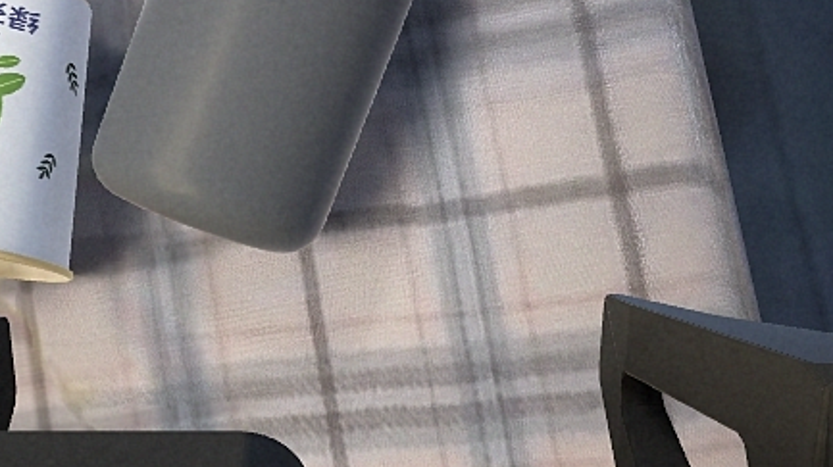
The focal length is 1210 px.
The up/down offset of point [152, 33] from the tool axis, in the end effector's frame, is 1 cm up.
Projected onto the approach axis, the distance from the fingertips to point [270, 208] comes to 13 cm.
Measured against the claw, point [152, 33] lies left.
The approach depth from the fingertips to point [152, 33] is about 15 cm.
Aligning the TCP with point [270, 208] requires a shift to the left.
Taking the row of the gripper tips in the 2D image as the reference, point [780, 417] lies below it.
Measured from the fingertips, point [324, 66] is 15 cm away.
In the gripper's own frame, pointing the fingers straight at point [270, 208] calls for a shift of 2 cm left and 3 cm down.
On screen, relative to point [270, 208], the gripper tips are lower.
